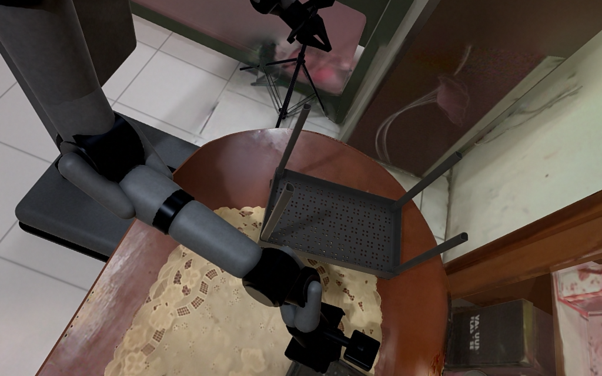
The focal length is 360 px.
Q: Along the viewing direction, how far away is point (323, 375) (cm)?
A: About 63.4 cm.
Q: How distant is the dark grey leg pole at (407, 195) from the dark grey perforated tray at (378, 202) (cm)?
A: About 7.7 cm.
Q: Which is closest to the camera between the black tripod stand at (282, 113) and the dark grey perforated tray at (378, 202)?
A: The dark grey perforated tray.
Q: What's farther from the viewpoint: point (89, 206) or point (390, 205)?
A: Point (89, 206).
